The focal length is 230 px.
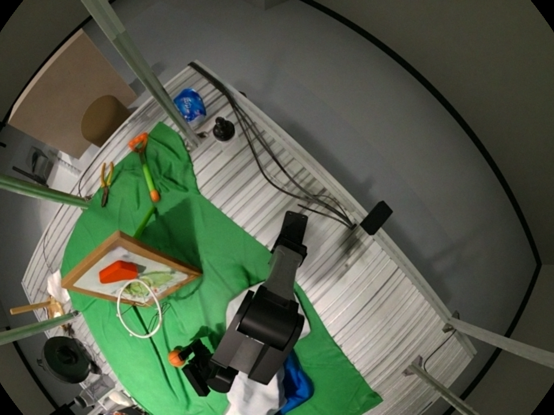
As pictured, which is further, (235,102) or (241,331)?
(235,102)

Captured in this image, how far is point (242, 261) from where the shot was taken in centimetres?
64.5

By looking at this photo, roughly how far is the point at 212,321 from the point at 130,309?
30.1cm

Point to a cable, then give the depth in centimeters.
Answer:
(310,200), 55.4 centimeters

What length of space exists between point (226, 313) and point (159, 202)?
0.408 meters

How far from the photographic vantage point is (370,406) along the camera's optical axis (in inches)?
22.24

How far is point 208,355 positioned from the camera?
1.598ft

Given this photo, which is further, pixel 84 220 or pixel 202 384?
pixel 84 220

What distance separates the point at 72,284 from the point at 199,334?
408 millimetres

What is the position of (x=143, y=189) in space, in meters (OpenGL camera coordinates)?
(-0.451, 0.060, -0.672)

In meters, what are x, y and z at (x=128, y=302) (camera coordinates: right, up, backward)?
(-0.446, -0.287, -0.534)

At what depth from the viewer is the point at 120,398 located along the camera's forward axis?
0.530m

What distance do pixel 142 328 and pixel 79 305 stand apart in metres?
0.335

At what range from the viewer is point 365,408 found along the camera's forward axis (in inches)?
22.26

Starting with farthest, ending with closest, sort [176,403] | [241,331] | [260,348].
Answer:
[176,403] → [260,348] → [241,331]

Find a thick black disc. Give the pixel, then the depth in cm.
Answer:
(74, 357), 52.5 cm

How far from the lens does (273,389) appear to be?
0.526 meters

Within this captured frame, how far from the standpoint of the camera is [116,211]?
2.171 ft

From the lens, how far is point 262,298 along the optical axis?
293 millimetres
